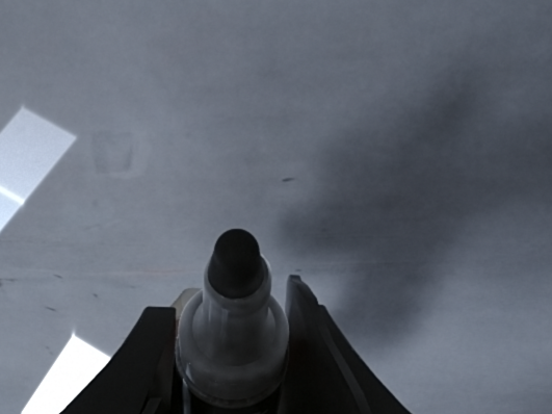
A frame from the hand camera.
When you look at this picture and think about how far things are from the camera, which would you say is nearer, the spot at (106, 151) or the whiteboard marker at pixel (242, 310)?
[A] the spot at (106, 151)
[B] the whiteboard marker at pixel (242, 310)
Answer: [B]
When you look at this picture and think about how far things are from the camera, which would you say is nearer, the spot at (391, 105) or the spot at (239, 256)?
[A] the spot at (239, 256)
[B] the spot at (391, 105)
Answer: [A]
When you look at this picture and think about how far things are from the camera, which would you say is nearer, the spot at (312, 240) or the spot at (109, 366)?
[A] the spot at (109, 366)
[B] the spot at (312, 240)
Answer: [A]
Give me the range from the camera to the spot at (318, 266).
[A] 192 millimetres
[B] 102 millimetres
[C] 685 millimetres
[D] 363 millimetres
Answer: [A]
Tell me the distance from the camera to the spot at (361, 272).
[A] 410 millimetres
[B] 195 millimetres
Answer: [B]
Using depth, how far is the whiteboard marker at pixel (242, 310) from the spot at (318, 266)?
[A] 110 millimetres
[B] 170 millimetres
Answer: [A]
